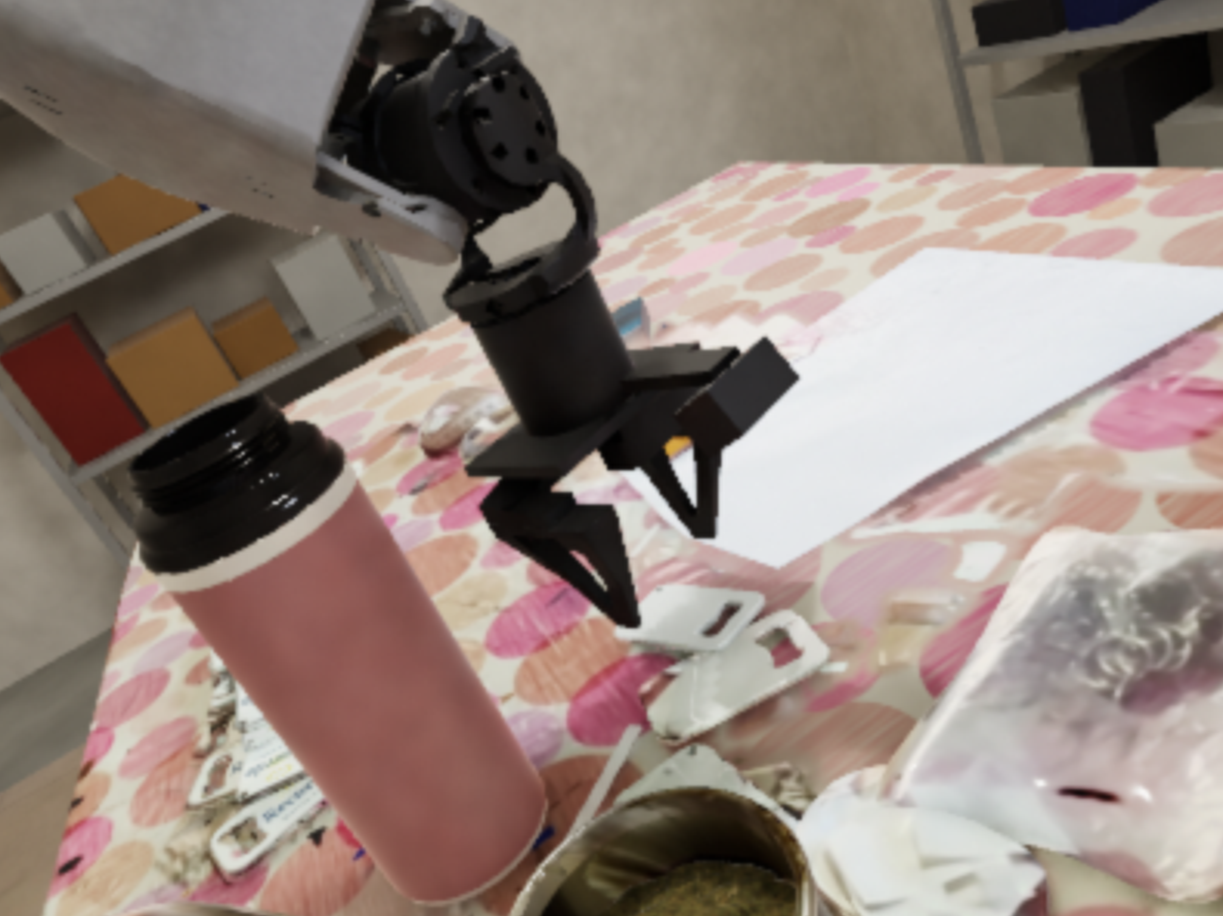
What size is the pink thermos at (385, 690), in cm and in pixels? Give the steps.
Real span ≈ 21.2 cm
Opposite edges: (179, 425), (519, 862)
Apparent span = √((519 − 179)² + (862 − 425)²) = 554 px
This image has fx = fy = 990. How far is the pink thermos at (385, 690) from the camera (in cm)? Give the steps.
Depth = focal length × real span ÷ apparent span = 990 × 21.2 ÷ 554 = 37.9 cm
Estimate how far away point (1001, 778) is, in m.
0.326
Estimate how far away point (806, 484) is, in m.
0.558
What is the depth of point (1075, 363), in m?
0.552
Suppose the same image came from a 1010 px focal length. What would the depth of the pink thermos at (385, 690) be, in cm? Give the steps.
Depth = focal length × real span ÷ apparent span = 1010 × 21.2 ÷ 554 = 38.6 cm
